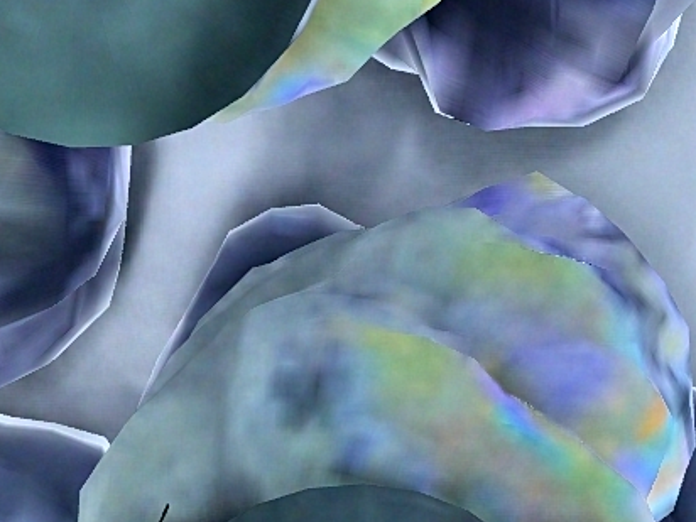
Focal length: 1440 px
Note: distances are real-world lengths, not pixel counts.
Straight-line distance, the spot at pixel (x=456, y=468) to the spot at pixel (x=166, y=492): two centimetres.
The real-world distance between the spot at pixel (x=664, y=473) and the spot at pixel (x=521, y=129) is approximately five centimetres.
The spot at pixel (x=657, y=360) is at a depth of twelve centimetres.
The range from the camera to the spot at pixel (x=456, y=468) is ten centimetres.
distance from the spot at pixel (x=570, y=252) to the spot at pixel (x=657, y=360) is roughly one centimetre
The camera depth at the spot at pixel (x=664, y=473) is twelve centimetres.
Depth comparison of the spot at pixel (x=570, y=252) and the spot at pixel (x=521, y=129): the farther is the spot at pixel (x=521, y=129).
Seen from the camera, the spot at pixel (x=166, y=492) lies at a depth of ten centimetres.
